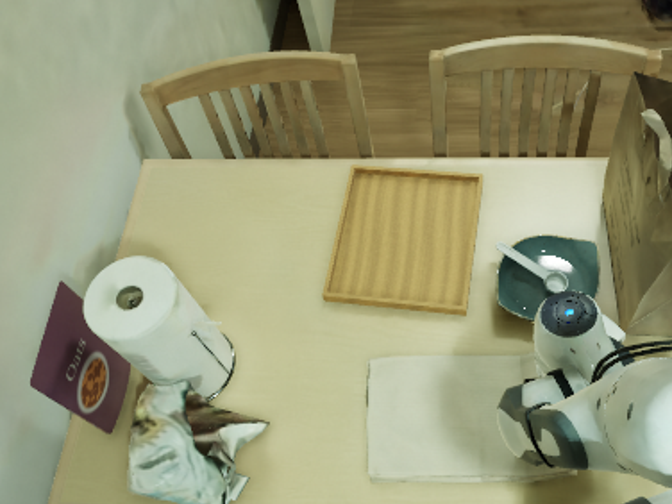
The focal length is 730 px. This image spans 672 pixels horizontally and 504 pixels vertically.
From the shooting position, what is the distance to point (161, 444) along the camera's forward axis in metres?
1.194

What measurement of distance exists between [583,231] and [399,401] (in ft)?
1.585

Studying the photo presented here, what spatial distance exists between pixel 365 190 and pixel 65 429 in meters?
0.755

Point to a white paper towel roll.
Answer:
(170, 326)

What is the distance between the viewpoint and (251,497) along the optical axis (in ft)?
4.073

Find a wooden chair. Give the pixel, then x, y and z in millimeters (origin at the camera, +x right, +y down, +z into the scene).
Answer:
(260, 63), at (-160, -402, 1599)

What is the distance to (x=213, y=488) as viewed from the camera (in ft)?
3.968

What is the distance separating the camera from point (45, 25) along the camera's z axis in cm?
138.8

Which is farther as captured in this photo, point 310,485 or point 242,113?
point 242,113

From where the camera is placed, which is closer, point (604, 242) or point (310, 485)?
point (310, 485)

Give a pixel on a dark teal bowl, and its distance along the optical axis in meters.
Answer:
(538,247), 1.363 meters

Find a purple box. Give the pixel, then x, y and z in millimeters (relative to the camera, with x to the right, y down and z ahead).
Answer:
(75,347), at (-420, 156, 1222)

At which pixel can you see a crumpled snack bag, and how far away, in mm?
[176, 463], 1190 mm

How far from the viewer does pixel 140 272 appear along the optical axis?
1.153 m

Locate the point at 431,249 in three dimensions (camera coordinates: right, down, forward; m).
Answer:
(0.185, -0.005, 1.407)

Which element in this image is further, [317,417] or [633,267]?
[317,417]

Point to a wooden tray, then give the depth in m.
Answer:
[426, 243], 1.415 m

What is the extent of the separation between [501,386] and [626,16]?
6.294ft

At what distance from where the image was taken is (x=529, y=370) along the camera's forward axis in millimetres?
1245

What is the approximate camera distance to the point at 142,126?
1.758 metres

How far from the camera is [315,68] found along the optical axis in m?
1.596

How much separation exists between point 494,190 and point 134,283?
2.353ft

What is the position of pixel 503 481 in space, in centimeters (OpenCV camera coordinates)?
(27.3, 37.5, 117.4)
